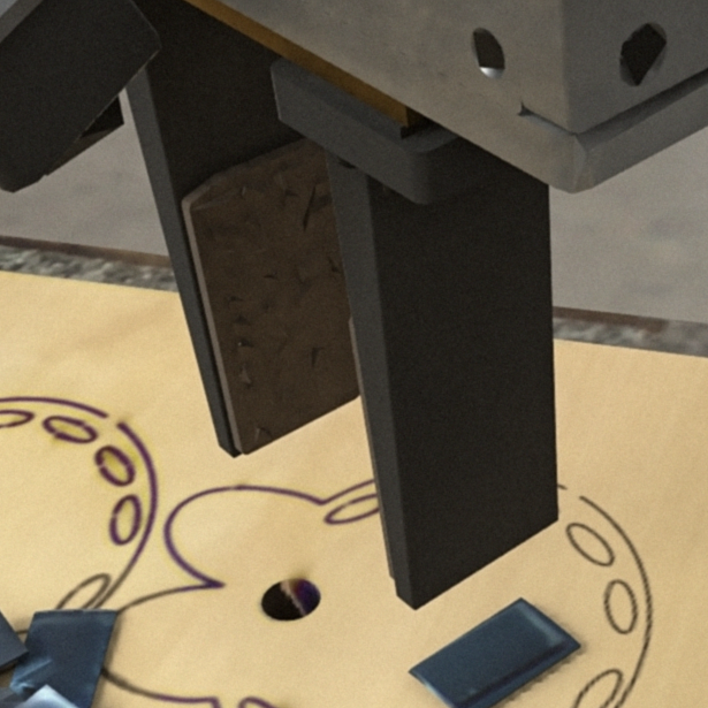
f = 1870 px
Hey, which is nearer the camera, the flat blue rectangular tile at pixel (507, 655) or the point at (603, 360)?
the flat blue rectangular tile at pixel (507, 655)
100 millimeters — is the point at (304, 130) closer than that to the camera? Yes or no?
no
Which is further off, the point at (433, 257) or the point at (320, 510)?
the point at (320, 510)
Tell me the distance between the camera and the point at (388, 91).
176 millimeters
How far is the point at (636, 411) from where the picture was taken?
359 millimeters
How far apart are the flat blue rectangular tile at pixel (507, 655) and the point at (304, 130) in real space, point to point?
135 millimeters
